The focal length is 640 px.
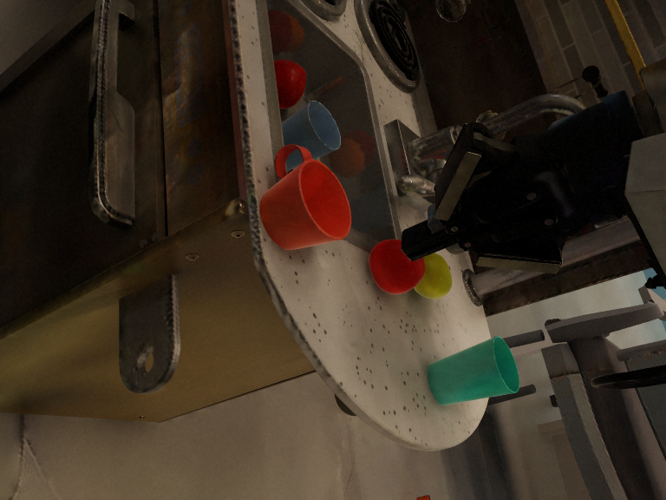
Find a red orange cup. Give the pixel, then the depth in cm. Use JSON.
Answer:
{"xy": [298, 194], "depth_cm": 40.9}

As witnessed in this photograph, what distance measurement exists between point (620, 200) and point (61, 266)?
46.2 centimetres

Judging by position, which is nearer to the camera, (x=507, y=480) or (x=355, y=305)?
(x=355, y=305)

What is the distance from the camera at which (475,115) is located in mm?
810

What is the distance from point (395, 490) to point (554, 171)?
4.130 ft

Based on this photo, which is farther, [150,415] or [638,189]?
[150,415]

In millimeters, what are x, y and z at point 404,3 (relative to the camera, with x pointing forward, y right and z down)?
(868, 97, -335)

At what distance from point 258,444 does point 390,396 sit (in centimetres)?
75.1

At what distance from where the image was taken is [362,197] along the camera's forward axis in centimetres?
63.7

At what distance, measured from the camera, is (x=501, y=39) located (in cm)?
81.6

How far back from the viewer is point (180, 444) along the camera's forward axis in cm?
103.1

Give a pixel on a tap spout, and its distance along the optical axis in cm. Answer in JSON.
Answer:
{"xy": [495, 124], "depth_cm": 62.5}

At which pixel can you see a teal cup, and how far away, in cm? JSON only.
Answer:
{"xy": [445, 381], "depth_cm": 54.0}

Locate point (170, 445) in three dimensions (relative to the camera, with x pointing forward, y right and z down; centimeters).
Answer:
(101.3, -25.9, 31.1)

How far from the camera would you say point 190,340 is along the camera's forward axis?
66.7cm

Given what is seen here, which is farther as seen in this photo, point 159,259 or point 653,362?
point 653,362

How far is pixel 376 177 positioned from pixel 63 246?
301 mm

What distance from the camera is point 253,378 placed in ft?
2.773

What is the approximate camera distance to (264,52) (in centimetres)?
52.3

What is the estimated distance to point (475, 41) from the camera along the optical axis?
84.0 cm
